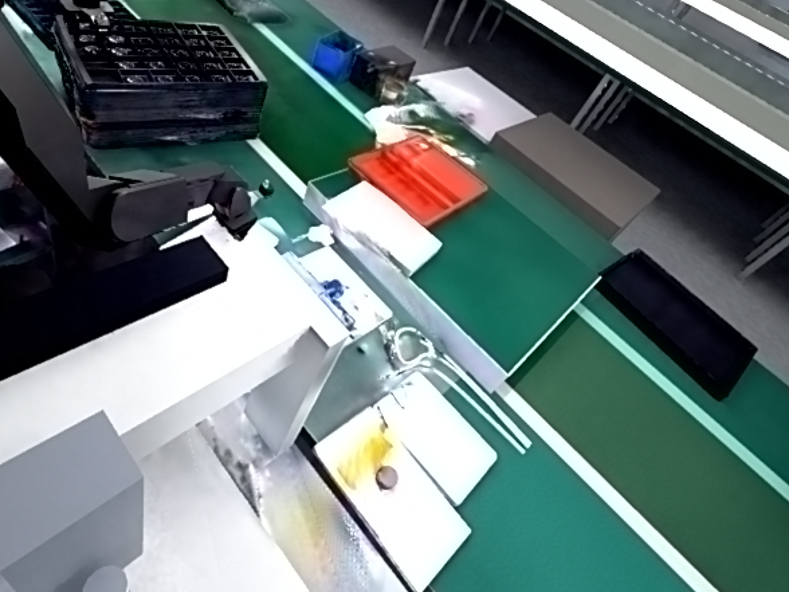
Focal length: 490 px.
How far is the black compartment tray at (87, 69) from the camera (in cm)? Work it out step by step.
Actual size ≈ 46.7 cm
Edge pixels: (66, 53), (246, 53)
Size in pixels = 246 - 66 = 180 px
Depth = focal length * actual size / size in pixels = 490 * 46.7 / 180 = 127.1 cm
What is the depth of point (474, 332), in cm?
112.4
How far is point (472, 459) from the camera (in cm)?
98.0
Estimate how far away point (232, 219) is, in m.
1.067
